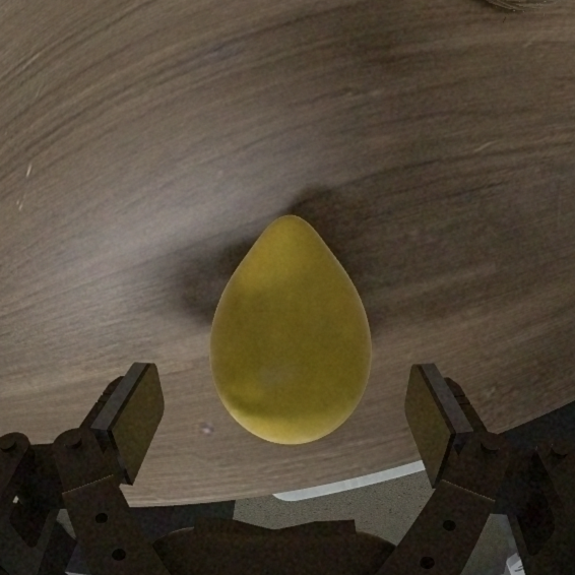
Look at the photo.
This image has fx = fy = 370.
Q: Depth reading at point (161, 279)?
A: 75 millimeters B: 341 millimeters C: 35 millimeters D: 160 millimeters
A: D: 160 millimeters
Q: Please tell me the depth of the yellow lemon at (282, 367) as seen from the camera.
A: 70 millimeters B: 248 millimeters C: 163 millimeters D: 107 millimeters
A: D: 107 millimeters
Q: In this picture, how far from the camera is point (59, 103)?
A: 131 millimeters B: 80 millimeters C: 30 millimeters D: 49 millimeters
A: A: 131 millimeters
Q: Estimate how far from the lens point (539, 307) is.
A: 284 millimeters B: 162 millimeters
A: B: 162 millimeters
